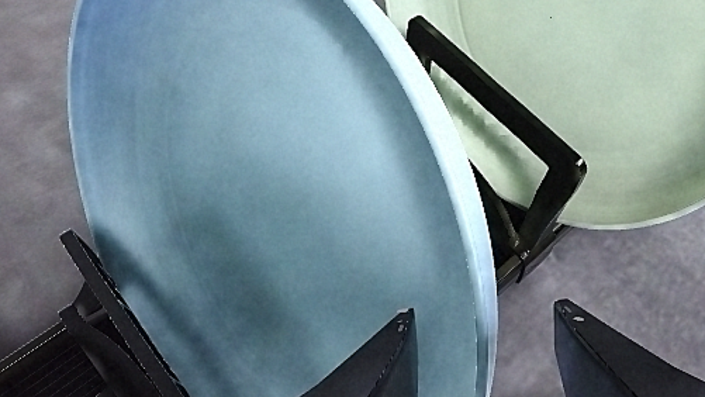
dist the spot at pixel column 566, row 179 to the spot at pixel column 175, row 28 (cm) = 15.8
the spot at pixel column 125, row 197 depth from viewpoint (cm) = 27.5
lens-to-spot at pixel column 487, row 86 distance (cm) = 25.4
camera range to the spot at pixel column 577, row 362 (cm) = 10.8
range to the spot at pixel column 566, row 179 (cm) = 24.6
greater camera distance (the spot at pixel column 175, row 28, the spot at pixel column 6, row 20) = spot at pixel column 6, row 20
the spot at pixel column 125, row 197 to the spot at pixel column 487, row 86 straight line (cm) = 15.7
